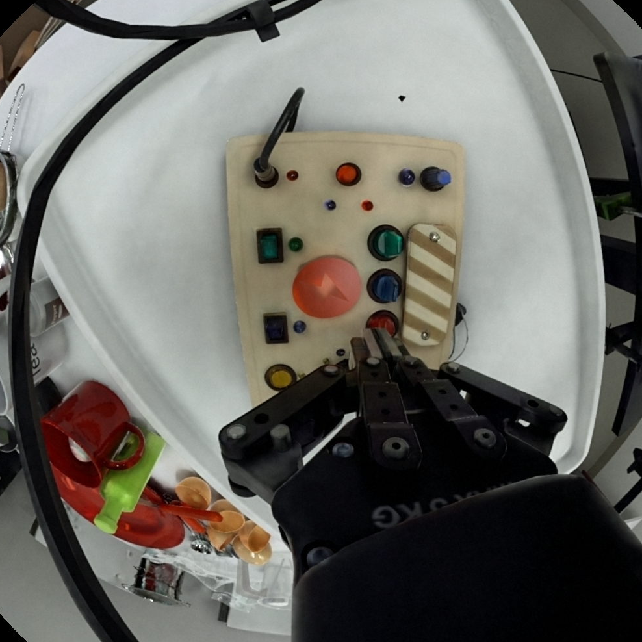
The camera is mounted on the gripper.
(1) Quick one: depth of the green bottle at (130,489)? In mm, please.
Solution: About 200 mm
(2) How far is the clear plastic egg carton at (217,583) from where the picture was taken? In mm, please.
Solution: About 369 mm
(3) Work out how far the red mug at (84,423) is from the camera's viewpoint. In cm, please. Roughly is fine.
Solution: About 20 cm
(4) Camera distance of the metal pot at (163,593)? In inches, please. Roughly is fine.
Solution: About 12 in
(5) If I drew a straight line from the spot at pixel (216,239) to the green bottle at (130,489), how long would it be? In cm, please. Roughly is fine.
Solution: About 23 cm
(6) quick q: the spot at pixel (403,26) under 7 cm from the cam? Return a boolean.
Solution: False
